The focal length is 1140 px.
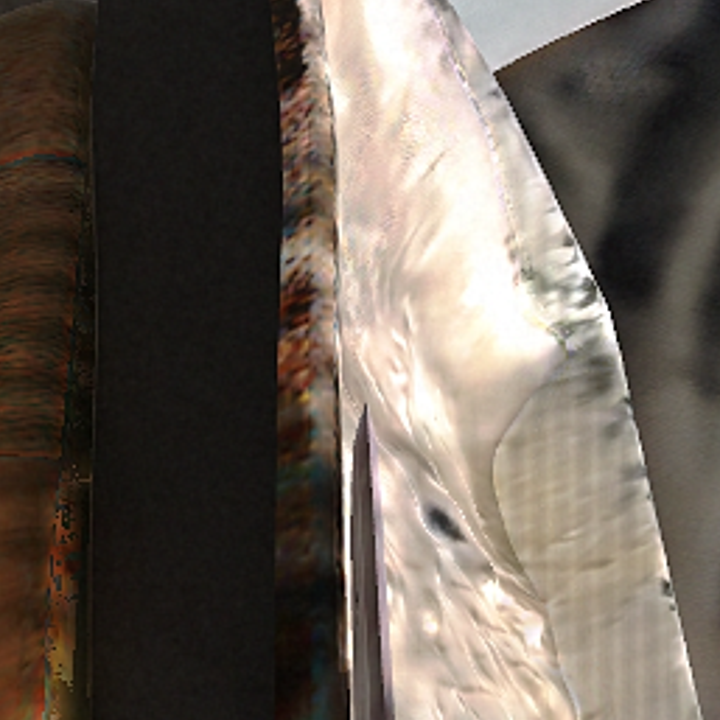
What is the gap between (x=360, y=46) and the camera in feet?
1.123

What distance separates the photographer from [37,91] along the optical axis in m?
0.275

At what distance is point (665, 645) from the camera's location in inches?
15.99

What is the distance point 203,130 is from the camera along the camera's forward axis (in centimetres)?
24.0

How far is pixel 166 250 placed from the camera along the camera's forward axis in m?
0.228

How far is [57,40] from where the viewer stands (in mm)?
290

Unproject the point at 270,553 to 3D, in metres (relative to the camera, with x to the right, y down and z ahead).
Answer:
(-0.014, 0.030, 0.171)

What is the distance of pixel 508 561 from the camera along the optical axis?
441 millimetres

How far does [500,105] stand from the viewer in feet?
1.279

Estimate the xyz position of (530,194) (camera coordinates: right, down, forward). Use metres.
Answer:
(0.061, -0.059, 0.423)
